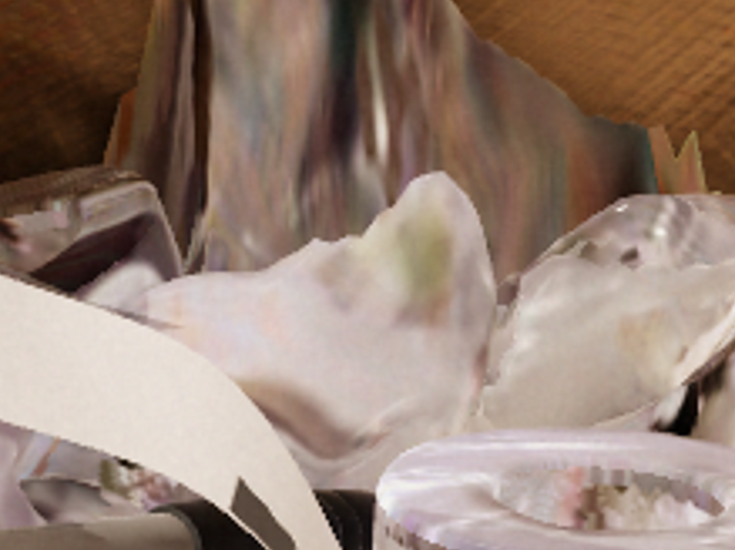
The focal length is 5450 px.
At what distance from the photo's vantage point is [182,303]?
898 millimetres

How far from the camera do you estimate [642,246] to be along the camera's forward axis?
0.896 m

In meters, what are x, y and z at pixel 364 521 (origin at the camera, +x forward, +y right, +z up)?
(0.832, -0.001, -0.038)

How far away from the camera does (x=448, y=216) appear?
0.891 meters

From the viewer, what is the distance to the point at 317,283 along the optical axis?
894 millimetres

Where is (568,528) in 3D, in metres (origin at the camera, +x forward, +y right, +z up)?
(0.801, 0.030, -0.037)

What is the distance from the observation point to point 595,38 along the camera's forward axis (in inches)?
36.61

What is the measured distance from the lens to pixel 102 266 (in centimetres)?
89.5

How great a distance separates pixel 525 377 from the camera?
2.889 feet

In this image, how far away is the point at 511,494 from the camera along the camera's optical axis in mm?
830

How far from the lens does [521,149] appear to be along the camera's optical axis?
92.5 cm

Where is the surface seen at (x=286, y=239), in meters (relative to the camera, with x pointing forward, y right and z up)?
(0.922, -0.014, 0.006)
